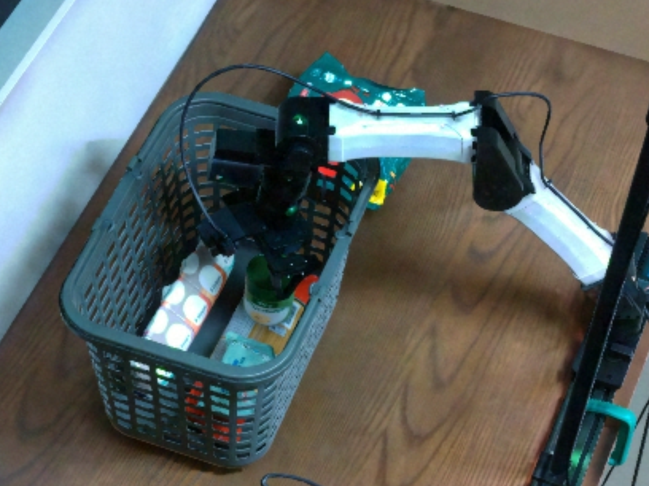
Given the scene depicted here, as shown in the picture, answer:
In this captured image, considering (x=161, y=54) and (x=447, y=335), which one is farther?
(x=161, y=54)

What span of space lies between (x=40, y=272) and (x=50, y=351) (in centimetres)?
14.1

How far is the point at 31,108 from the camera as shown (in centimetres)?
268.0

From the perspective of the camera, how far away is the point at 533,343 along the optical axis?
9.383ft

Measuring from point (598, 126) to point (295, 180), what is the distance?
72.5cm

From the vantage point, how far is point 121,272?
2683mm

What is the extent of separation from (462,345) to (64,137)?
0.610 m

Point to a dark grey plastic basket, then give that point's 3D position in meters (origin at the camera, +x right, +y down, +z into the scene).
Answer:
(170,408), at (-0.191, 0.207, 2.599)

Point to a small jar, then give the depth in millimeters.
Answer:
(283, 308), 2763 millimeters

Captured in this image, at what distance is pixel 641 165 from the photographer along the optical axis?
2.229 m

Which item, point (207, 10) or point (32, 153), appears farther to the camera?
point (207, 10)

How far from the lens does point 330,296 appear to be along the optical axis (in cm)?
274.5

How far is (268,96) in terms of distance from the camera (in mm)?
3151

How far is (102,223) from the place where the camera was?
2607mm

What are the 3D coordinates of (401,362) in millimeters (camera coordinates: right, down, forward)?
(104, 163, 2829)

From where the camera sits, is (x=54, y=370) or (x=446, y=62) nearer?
(x=54, y=370)

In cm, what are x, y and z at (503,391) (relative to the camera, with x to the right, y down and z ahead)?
(24.0, 20.0, 280.4)

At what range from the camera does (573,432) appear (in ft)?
8.560

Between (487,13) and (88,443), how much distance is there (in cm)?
101.1
